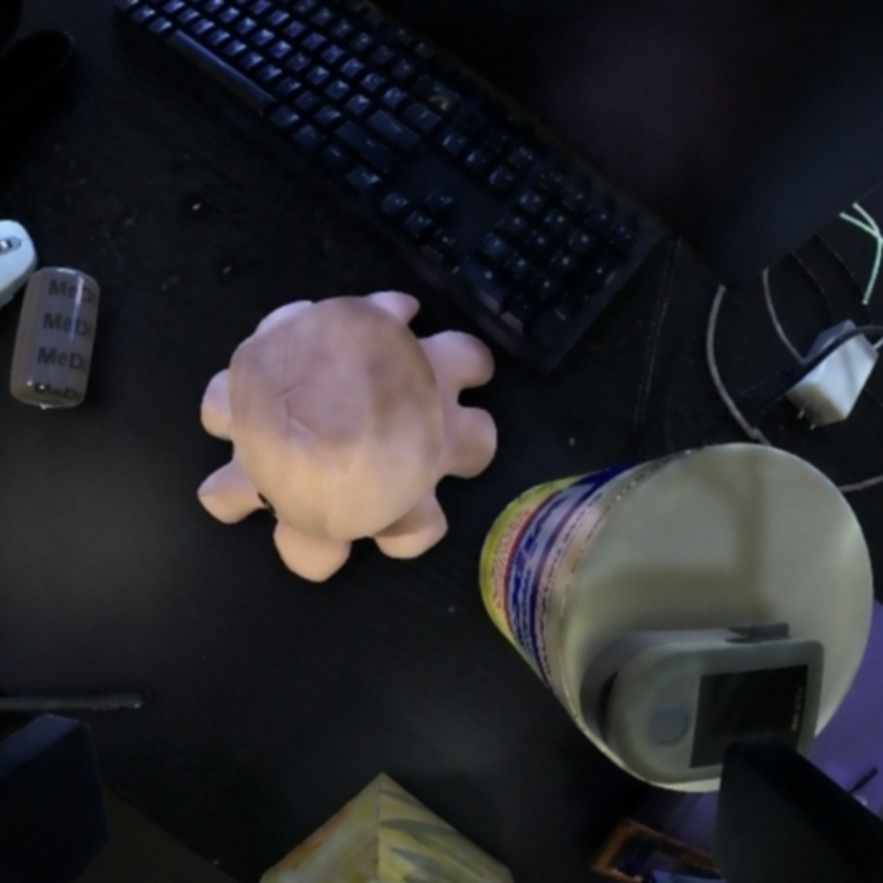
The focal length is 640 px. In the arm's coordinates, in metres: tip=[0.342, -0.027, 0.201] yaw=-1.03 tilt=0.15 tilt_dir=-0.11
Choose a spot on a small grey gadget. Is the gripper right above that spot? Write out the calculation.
Small grey gadget: pixel (691, 695)
Spot straight below the gripper: (395, 586)
Offset right in the image ~ 0.065 m
Offset up in the image ~ -0.003 m
Image right, in the arm's axes = (cos(yaw), sin(yaw)) = (cos(-1.03), sin(-1.03)) = (0.515, -0.857)
Image up, in the arm's axes = (-sin(yaw), cos(yaw)) = (0.857, 0.515)
Move = offset right * image right + offset up * image up = 0.065 * (0.515, -0.857) + (-0.003) * (0.857, 0.515) = (0.031, -0.057) m
Target = tip + move = (0.342, -0.027) + (0.031, -0.057) = (0.373, -0.084) m
Length of the move = sqrt(0.031**2 + (-0.057)**2) = 0.065 m
Lined up (within 0.02 m)? 0.065 >= 0.02, so no
